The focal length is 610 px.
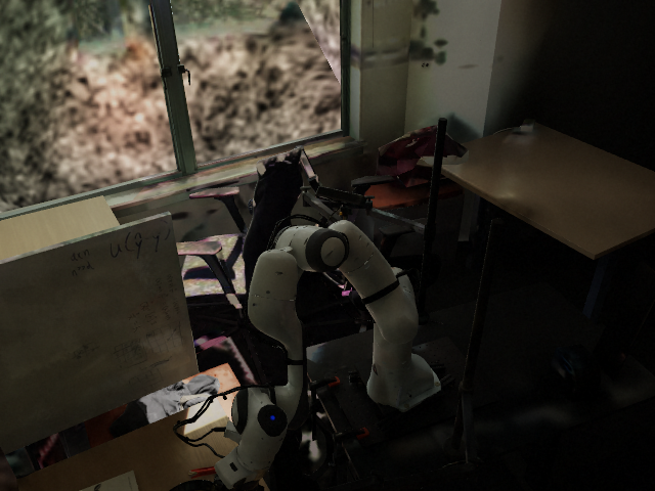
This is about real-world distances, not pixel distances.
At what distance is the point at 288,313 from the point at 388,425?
56.1cm

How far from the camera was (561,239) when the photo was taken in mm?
2836

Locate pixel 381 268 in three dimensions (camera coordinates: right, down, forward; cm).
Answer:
(13.6, 5.8, 153.5)

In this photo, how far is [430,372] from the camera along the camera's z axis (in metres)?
1.798

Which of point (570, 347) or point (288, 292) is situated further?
point (570, 347)

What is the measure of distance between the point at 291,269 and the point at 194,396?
3.451 ft

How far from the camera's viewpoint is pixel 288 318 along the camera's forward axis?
4.563ft

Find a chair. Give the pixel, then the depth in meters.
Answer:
(226, 272), 2.843 meters

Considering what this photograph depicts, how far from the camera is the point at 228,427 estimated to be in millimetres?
1463

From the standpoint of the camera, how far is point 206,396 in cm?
224.5

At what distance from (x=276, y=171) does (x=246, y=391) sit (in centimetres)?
137.4

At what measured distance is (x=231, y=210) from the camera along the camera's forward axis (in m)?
3.065

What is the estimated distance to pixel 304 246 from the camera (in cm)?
139.7

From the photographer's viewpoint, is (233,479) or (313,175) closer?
(233,479)

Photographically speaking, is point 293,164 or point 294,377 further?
point 293,164

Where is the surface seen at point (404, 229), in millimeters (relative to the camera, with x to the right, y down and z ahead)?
(344, -71, 2696)

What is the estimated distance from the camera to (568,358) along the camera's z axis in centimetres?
181.1

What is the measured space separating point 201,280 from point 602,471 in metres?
1.979
